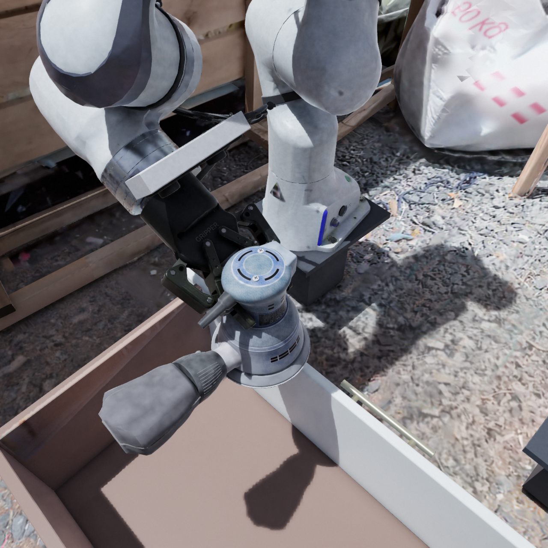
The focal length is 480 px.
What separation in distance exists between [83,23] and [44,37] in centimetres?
3.7

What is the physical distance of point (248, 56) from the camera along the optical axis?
1.26 metres

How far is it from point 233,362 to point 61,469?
0.41m

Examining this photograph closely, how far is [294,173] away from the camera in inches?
29.78

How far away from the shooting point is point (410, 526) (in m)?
0.72

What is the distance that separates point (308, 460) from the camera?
31.44 inches

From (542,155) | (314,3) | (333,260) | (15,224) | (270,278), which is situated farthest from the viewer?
(542,155)

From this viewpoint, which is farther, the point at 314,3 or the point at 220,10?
the point at 220,10

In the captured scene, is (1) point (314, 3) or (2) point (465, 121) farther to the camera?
(2) point (465, 121)

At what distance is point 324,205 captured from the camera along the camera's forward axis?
810 millimetres

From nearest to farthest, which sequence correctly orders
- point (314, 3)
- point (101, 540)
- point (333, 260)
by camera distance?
1. point (314, 3)
2. point (101, 540)
3. point (333, 260)

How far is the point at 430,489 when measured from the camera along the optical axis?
23.74 inches

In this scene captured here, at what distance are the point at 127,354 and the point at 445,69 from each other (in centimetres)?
102.1

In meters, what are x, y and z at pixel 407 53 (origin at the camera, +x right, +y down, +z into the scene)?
(0.353, -0.585, 1.263)

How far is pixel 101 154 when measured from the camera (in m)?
0.49

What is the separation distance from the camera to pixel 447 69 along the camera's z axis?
118.9 cm

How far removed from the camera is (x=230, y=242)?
52.6 cm

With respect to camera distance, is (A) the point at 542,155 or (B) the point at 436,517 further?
(A) the point at 542,155

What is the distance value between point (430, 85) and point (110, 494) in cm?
117.1

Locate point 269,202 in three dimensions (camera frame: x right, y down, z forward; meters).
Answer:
(-0.007, -0.125, 0.839)

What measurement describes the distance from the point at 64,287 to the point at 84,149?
593 mm

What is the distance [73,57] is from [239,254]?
23.2cm

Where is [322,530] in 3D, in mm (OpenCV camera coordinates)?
(74, 392, 730)
